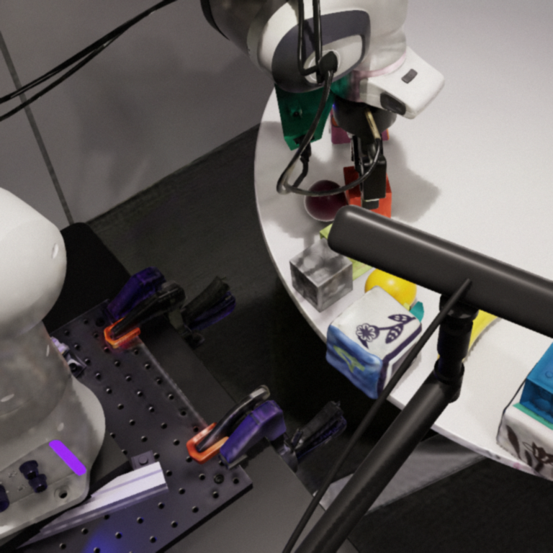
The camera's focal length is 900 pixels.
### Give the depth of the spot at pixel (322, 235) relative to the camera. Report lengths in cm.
110.1 centimeters

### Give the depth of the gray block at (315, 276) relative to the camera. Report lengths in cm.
106.1 centimeters

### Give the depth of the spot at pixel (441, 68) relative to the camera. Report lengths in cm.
134.4 centimeters

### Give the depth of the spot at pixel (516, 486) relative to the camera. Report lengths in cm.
171.5 centimeters

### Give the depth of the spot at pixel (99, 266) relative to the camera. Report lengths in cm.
114.1 centimeters

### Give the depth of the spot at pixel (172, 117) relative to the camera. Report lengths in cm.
213.6 centimeters

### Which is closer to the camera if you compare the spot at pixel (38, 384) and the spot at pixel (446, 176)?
the spot at pixel (38, 384)

